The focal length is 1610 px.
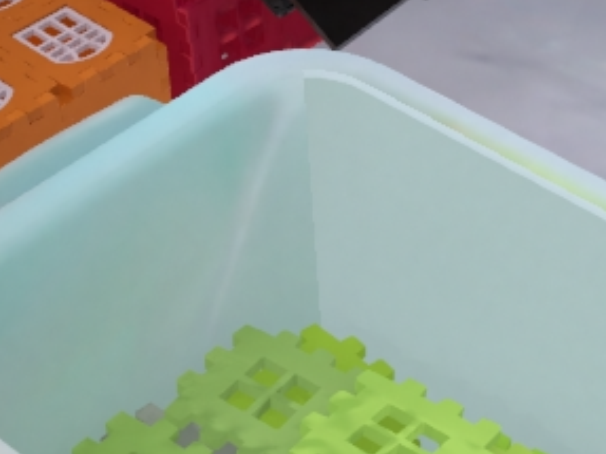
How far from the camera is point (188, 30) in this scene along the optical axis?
0.62 meters

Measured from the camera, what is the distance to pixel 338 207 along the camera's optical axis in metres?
0.50

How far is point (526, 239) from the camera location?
45.3 cm

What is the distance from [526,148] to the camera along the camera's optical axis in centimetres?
44.6

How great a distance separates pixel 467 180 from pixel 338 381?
7.9cm

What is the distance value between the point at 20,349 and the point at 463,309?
13.4 cm

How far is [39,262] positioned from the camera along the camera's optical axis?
0.43 meters

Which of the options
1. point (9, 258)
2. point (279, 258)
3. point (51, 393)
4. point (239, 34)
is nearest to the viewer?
point (9, 258)

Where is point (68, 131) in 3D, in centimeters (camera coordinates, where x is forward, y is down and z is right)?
(46.6, -2.7, -6.7)

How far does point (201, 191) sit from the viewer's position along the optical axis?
0.47 metres

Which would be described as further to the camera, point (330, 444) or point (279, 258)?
point (279, 258)

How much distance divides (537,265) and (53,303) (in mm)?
135

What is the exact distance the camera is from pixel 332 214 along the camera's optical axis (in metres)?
0.51

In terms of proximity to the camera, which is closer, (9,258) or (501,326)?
(9,258)

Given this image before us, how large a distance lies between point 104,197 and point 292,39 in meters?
0.24

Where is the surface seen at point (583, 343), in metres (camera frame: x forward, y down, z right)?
(0.458, 0.033, 0.081)

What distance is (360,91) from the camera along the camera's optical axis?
0.47m
